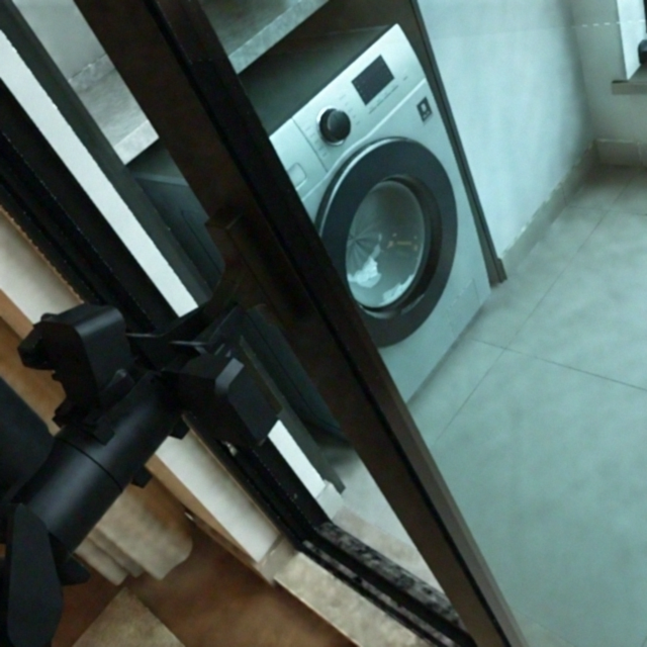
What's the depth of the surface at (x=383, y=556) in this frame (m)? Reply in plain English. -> Seen from the camera, the surface at (x=383, y=556) lies at a depth of 1.50 m.
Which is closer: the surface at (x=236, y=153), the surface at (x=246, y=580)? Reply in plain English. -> Between the surface at (x=236, y=153) and the surface at (x=246, y=580), the one closer to the camera is the surface at (x=236, y=153).
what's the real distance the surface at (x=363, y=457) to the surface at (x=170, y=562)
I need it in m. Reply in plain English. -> The distance from the surface at (x=363, y=457) to the surface at (x=170, y=562) is 1.12 m.
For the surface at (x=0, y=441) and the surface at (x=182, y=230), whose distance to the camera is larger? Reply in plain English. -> Comparing how far the surface at (x=0, y=441) and the surface at (x=182, y=230) are from the camera, the farther is the surface at (x=182, y=230).
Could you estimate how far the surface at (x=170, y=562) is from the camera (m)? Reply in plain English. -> The surface at (x=170, y=562) is at a depth of 1.65 m.
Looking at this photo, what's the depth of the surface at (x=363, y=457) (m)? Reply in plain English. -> The surface at (x=363, y=457) sits 0.72 m from the camera.
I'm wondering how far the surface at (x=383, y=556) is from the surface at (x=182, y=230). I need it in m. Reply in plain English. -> Straight-line distance, the surface at (x=182, y=230) to the surface at (x=383, y=556): 0.85 m.
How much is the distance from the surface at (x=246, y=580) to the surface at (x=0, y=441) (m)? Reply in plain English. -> The vector from the surface at (x=246, y=580) to the surface at (x=0, y=441) has a length of 1.38 m.
